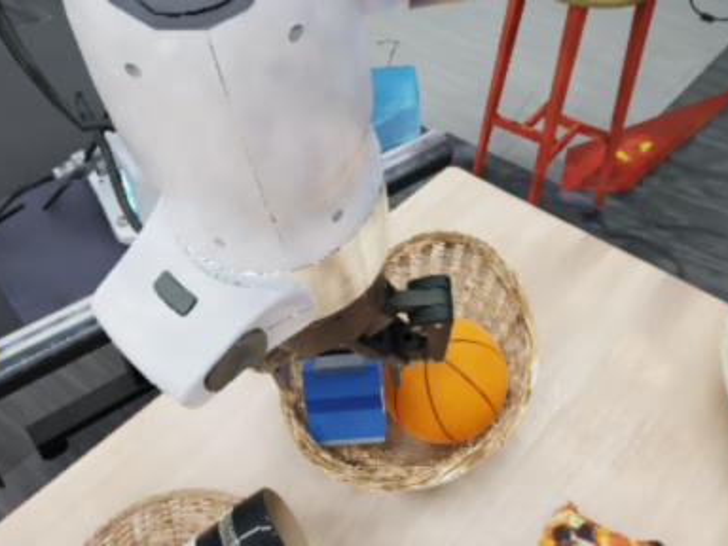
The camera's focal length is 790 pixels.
3D dist the stool seen at [611, 139] to the surface at [118, 501] - 1.894 metres
camera depth of the brown basket seen at [118, 537] - 0.464 metres
the stool seen at [611, 139] observed depth - 2.153 metres
lens-to-surface at [228, 109] distance - 0.214 metres
the surface at [118, 501] distance from lens - 0.532 metres
lens-to-surface at [344, 84] distance - 0.234 metres
